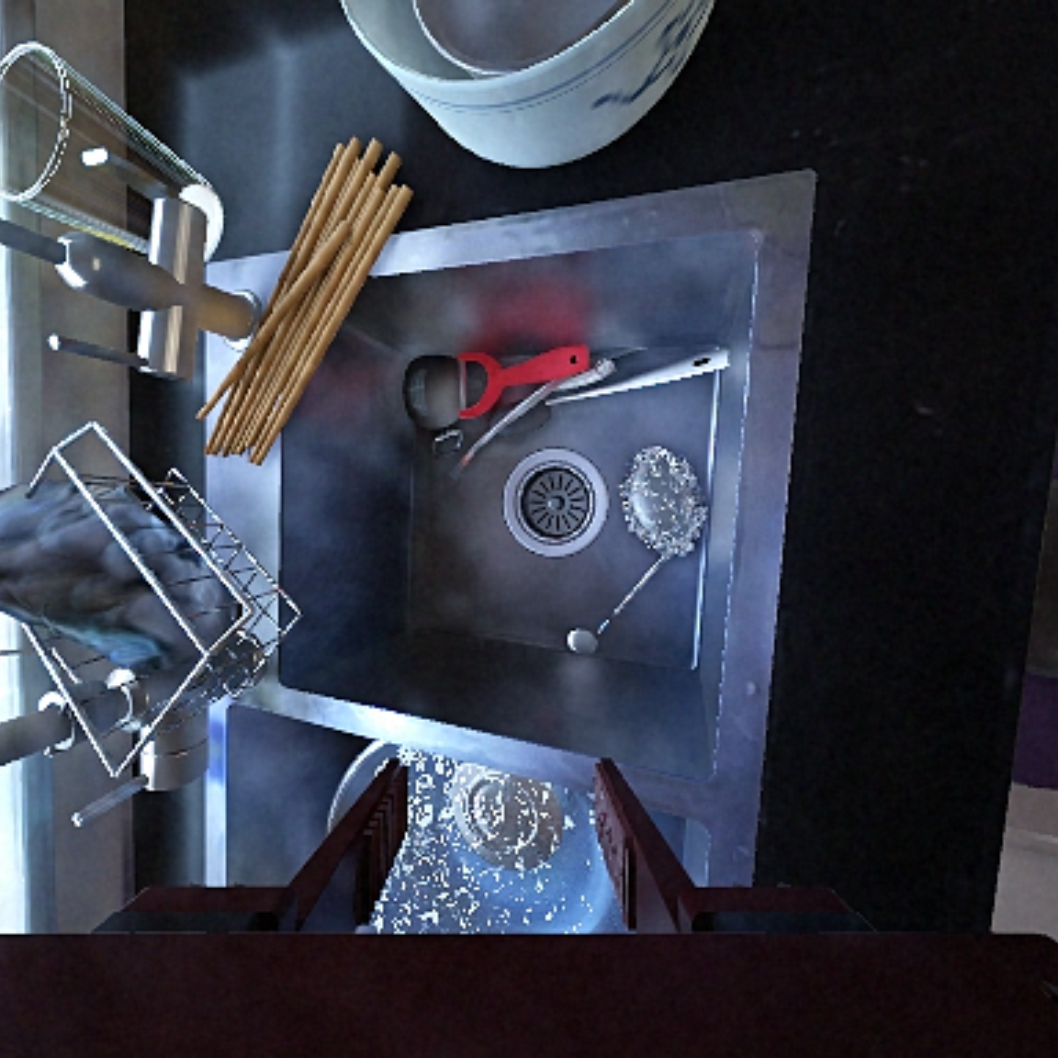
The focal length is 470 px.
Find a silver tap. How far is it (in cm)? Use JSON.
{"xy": [183, 224], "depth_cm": 30.1}
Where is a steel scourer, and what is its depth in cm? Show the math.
Location: (651, 491)
Edge pixels: (624, 512), (700, 493)
Apparent span = √((700 − 624)² + (512 − 493)²) = 78 px
True span ≈ 7.0 cm
Depth = focal length × true span ÷ apparent span = 470 × 7.0 ÷ 78 = 42.2 cm
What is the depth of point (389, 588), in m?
0.508
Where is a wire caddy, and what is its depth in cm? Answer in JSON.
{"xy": [100, 701], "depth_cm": 27.8}
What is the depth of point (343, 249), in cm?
32.1
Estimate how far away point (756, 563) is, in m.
0.254
